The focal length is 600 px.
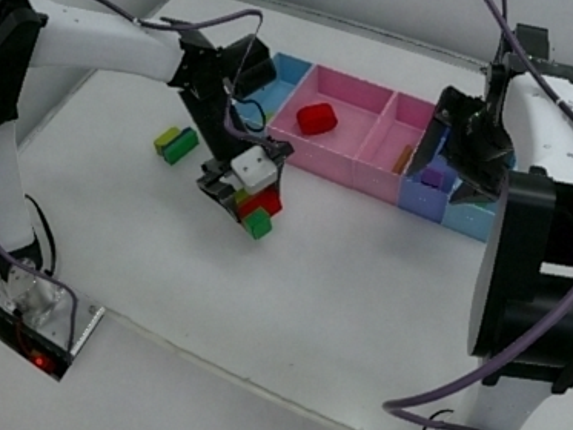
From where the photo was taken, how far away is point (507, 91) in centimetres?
48.6

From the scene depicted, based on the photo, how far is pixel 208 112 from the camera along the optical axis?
2.391 ft

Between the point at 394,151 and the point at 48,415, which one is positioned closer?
the point at 48,415

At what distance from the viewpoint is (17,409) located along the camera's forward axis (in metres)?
0.750

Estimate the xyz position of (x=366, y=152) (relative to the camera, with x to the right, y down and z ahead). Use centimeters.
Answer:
(12.2, -9.5, 90.3)

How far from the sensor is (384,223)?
34.95 inches

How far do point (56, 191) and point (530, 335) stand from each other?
856 millimetres

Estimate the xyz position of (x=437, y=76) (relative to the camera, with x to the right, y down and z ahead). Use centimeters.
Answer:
(27.9, -25.8, 106.0)

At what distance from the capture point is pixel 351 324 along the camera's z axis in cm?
80.0

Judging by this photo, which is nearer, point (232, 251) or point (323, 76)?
point (232, 251)

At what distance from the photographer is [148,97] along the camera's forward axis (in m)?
1.068

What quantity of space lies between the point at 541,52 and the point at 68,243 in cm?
72.9

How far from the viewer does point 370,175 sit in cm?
87.3

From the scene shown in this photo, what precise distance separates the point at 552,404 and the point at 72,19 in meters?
0.737

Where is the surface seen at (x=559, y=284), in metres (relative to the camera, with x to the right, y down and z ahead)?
(0.171, 0.046, 0.345)

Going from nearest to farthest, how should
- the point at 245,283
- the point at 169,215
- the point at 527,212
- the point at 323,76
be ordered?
the point at 527,212 → the point at 245,283 → the point at 169,215 → the point at 323,76

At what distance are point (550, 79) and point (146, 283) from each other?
619 mm

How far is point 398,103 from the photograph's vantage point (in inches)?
37.88

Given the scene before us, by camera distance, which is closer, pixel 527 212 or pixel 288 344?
pixel 527 212

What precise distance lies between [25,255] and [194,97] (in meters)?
0.292

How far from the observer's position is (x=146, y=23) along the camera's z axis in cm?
59.8

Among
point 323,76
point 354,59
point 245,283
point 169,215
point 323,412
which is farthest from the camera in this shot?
point 354,59

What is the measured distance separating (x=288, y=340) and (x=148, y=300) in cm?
21.0
